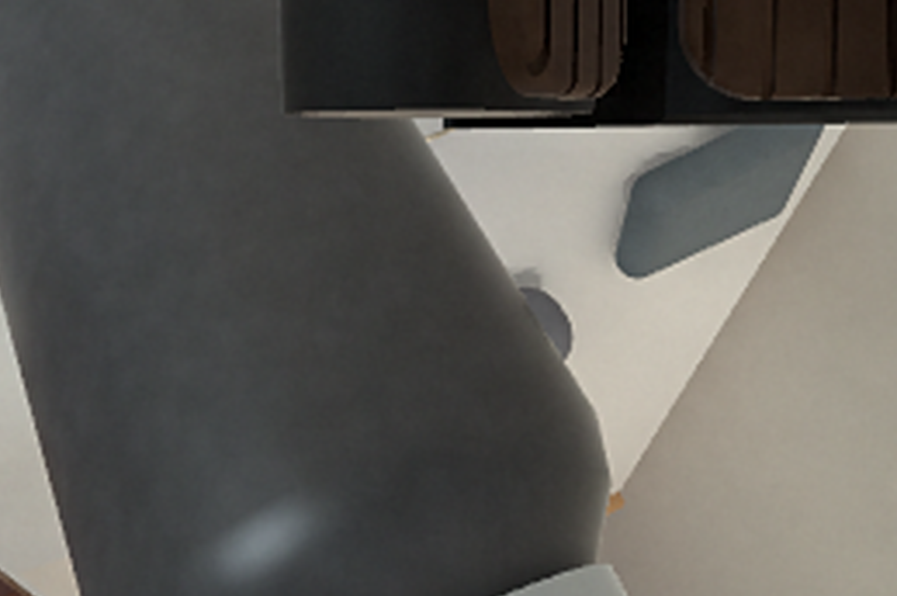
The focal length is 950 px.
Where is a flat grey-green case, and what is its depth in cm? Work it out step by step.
Pixel: (756, 157)
Edge pixels: (617, 241), (816, 141)
Span in pixels = sqrt((816 - 617)^2 + (241 - 141)^2) = 223 px
Real span: about 12.4 cm
Depth = focal length * real span / span in pixels = 950 * 12.4 / 223 = 52.8 cm
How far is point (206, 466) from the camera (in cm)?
13.0
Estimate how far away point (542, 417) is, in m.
0.139
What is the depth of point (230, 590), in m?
0.125
